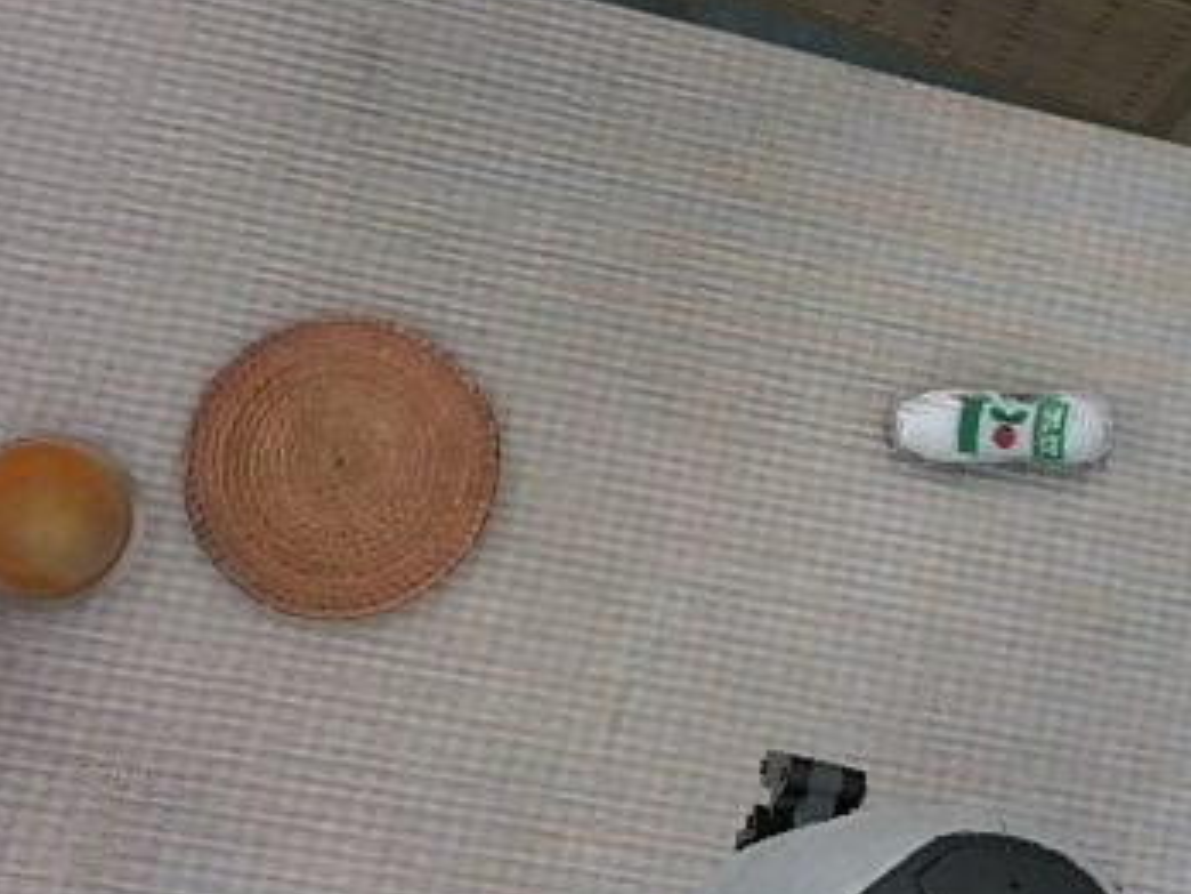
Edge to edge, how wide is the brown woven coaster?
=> About 6.2 inches.
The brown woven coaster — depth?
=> About 36.9 inches.
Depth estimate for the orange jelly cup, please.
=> About 34.3 inches.
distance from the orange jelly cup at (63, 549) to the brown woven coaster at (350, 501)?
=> About 5.4 inches.
